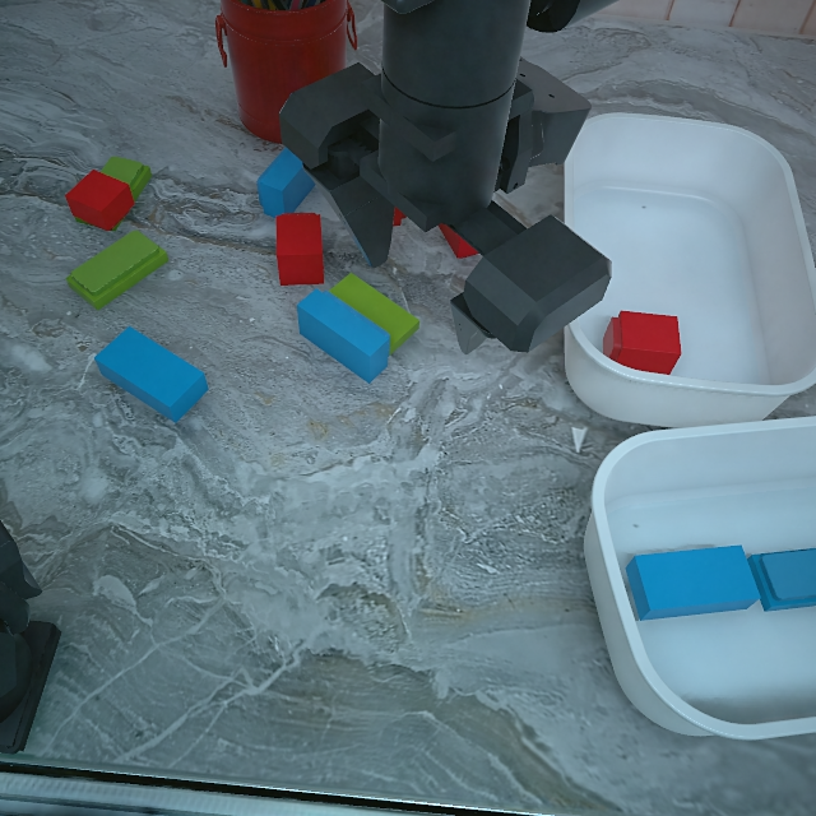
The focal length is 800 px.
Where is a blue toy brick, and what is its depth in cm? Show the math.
Pixel: (316, 323)
Endpoints: (300, 302), (387, 364)
Size in the image = √((387 − 300)² + (364 − 302)²) = 107 px
Physical size ≈ 7.1 cm
Distance = focal length × physical size ÷ size in the image = 800 × 7.1 ÷ 107 = 53.1 cm
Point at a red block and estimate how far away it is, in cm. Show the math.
Pixel: (301, 254)
Endpoints: (298, 213), (300, 284)
Size in the image = √((300 − 298)² + (284 − 213)²) = 71 px
Physical size ≈ 5.0 cm
Distance = focal length × physical size ÷ size in the image = 800 × 5.0 ÷ 71 = 56.3 cm
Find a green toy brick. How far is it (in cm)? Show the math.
Pixel: (139, 250)
Endpoints: (79, 295), (154, 242)
Size in the image = √((154 − 79)² + (295 − 242)²) = 92 px
Physical size ≈ 6.4 cm
Distance = focal length × physical size ÷ size in the image = 800 × 6.4 ÷ 92 = 55.7 cm
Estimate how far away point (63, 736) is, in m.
0.410
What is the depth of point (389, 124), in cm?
34.3
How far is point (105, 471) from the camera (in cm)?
49.2
